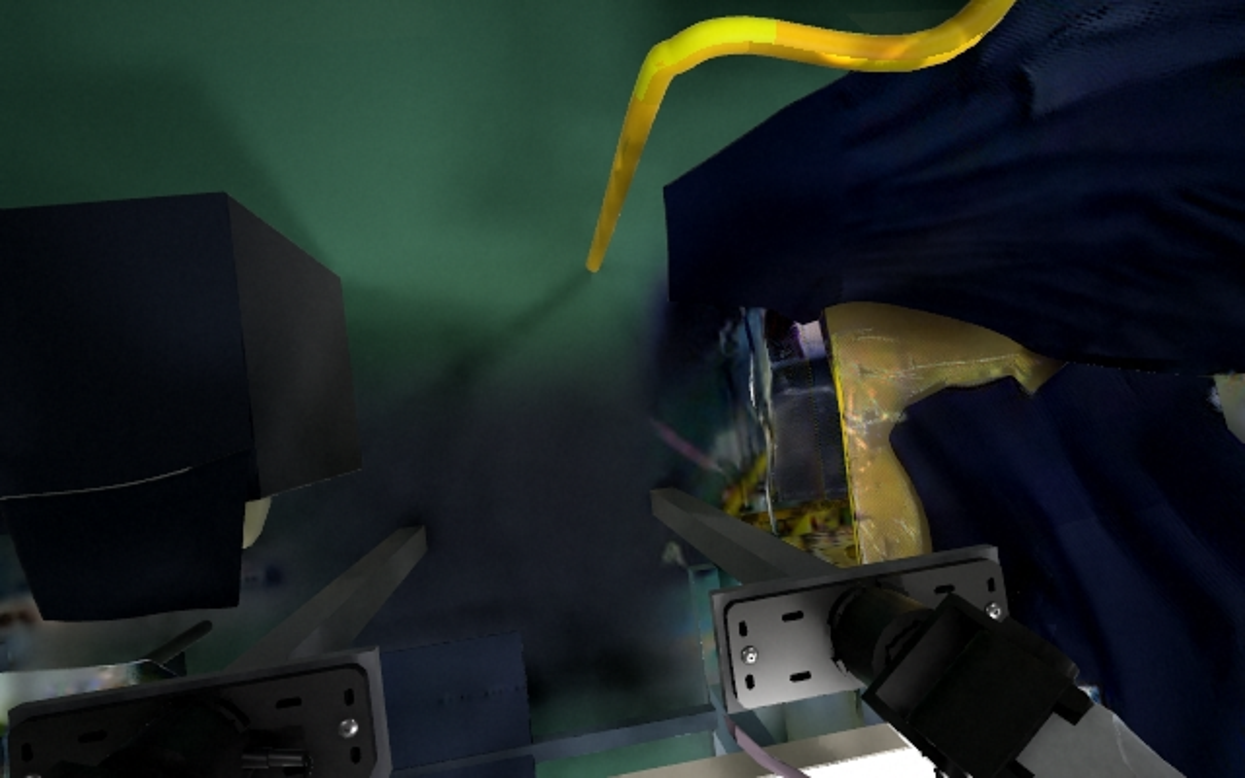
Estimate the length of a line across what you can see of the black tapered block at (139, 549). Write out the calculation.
True size ~ 12.0 cm
Edge pixels: (126, 484), (152, 614)
Apparent size = sqrt((152 - 126)**2 + (614 - 484)**2) = 133 px
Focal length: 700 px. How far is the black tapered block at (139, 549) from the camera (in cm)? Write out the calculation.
Distance from the camera = focal length * true size / apparent size = 700 * 12.0 / 133 = 63.2 cm
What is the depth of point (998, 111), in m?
0.55
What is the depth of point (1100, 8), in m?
0.55
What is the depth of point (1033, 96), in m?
0.56
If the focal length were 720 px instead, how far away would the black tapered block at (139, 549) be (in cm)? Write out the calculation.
Distance from the camera = focal length * true size / apparent size = 720 * 12.0 / 133 = 65.0 cm
